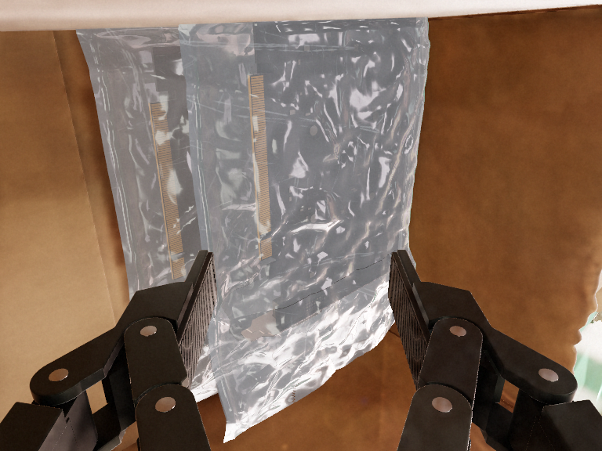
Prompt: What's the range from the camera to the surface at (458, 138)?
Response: 26.3 cm

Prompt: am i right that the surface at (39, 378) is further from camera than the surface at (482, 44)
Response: nope

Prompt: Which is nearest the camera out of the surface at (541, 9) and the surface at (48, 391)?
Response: the surface at (48, 391)

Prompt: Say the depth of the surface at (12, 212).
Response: 18.2 cm

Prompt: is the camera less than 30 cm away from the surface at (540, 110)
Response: yep

